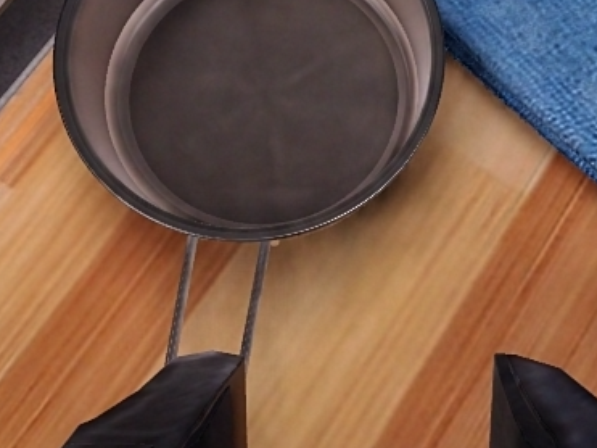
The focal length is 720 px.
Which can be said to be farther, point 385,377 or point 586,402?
point 385,377

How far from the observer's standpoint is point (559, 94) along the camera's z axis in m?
0.192

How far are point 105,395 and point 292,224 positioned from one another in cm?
7.1

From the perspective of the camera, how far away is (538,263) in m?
0.194

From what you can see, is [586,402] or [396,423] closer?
[586,402]

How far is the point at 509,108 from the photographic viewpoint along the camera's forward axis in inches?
8.02

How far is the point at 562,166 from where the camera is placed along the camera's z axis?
0.199 metres

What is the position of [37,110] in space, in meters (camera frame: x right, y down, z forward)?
(-0.074, -0.033, 0.215)

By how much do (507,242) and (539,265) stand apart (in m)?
0.011

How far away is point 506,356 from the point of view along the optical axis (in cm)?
11.8

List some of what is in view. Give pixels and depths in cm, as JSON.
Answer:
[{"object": "silver vessel", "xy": [303, 44], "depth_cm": 21.1}]

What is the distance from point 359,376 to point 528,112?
0.288ft

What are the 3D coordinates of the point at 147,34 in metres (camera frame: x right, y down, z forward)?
(-0.044, -0.055, 0.215)

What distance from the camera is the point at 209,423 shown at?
0.101 m

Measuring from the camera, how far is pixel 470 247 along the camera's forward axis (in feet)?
0.644

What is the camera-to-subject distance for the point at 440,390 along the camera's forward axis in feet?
0.620

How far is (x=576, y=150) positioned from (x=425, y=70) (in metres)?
0.048
